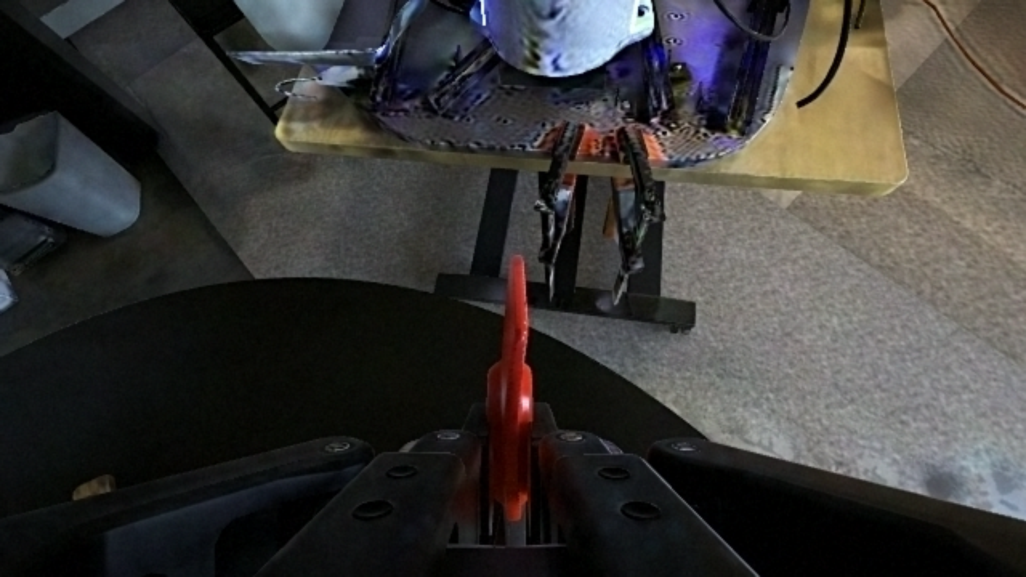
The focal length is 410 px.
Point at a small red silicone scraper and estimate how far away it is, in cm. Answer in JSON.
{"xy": [507, 404], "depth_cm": 8.0}
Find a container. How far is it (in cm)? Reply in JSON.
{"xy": [55, 175], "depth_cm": 115.2}
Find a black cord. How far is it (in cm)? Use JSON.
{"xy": [847, 16], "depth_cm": 38.3}
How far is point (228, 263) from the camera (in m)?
1.285
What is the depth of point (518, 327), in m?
0.069
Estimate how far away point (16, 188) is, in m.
1.118
